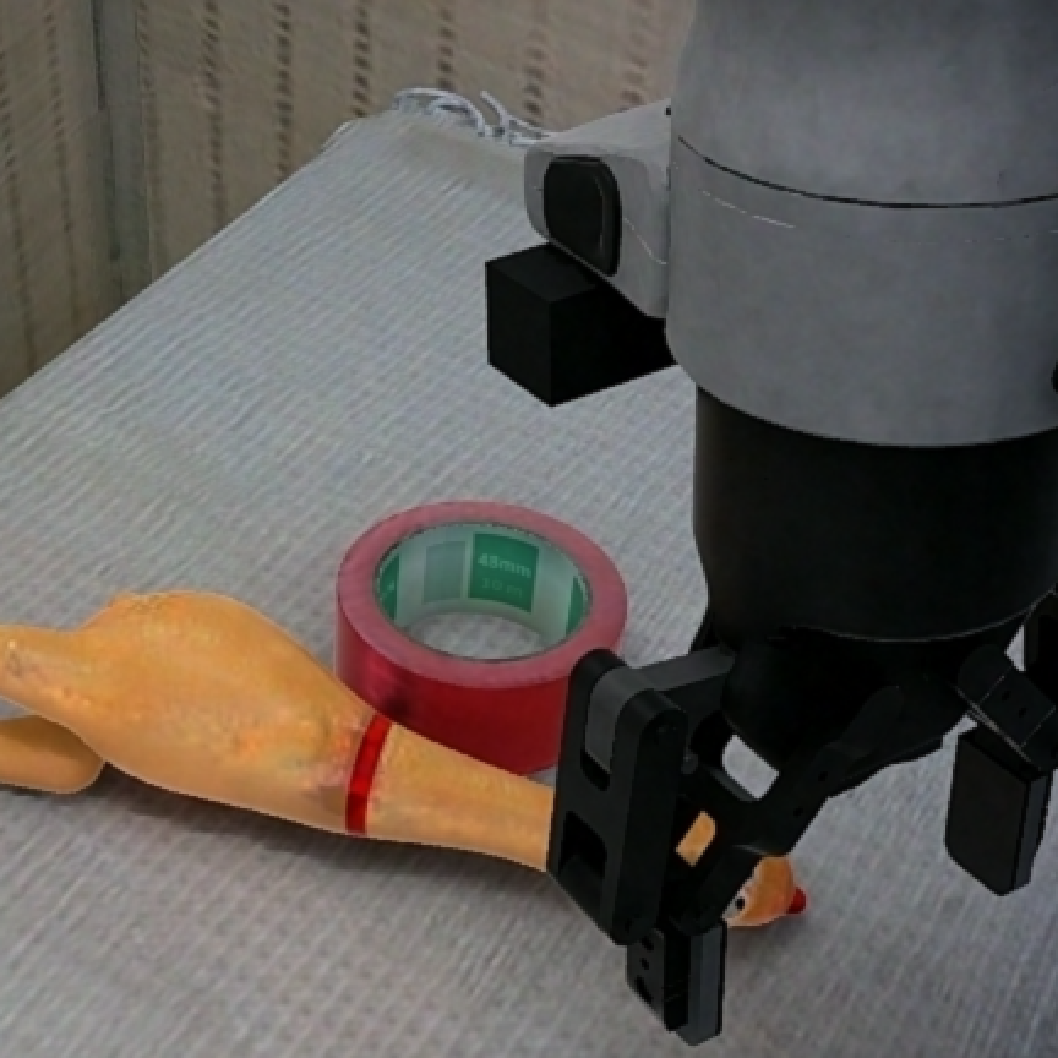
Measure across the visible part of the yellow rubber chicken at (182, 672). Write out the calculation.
Real size ≈ 6.5 cm
Edge pixels: (164, 788), (196, 592)
Apparent size = √((196 - 164)² + (788 - 592)²) = 199 px
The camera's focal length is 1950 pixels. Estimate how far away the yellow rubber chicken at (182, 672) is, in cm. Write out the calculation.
Distance from the camera = focal length × real size / apparent size = 1950 × 6.5 / 199 = 63.7 cm
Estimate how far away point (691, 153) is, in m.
0.35
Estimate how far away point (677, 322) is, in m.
0.37
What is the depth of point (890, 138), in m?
0.32
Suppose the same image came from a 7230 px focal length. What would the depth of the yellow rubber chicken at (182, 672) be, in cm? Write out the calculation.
Distance from the camera = focal length × real size / apparent size = 7230 × 6.5 / 199 = 236.2 cm
